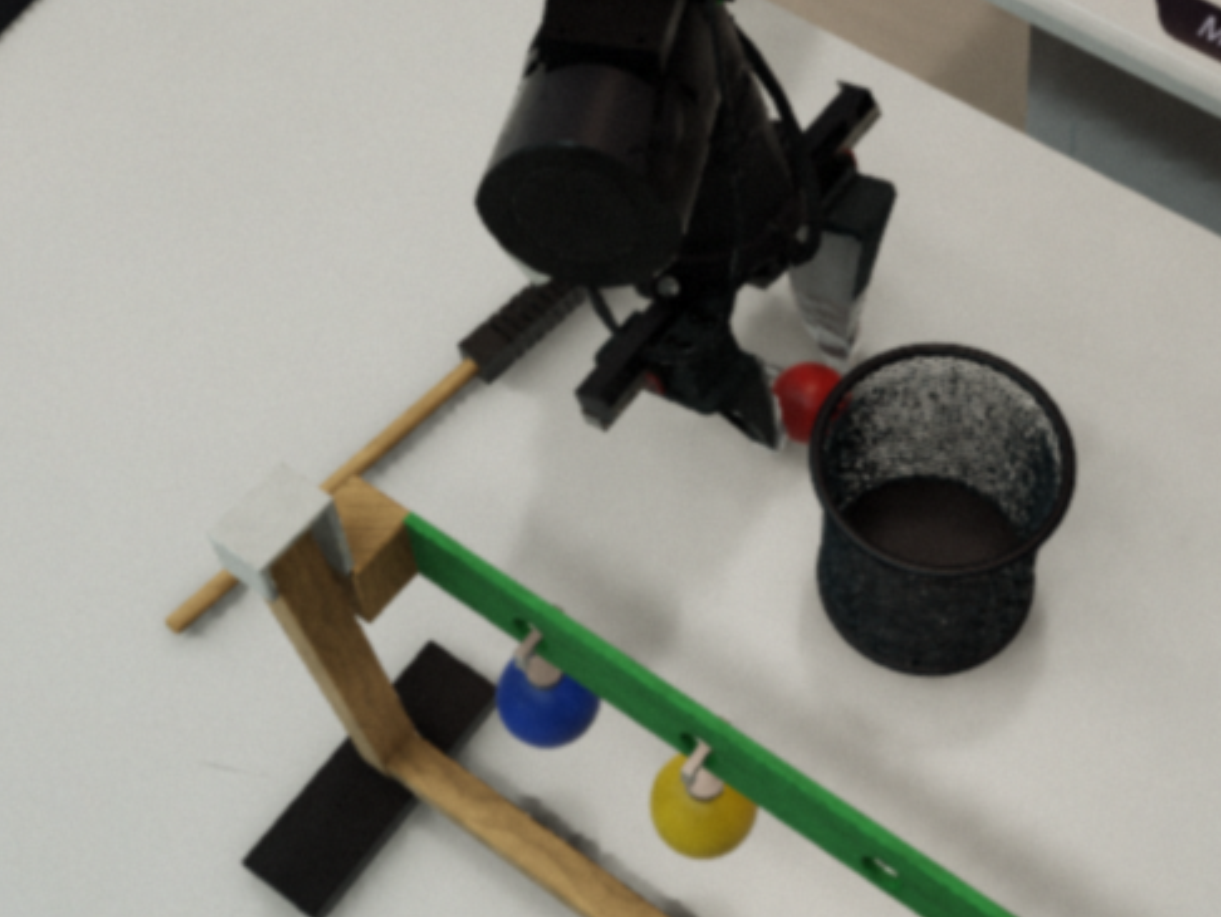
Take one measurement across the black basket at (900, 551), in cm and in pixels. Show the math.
Physical size ≈ 8.2 cm
Opposite edges: (821, 508), (1067, 508)
Apparent size = 1067 - 821 = 246 px
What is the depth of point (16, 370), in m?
0.709
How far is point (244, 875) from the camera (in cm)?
59.3
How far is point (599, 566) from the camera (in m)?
0.659
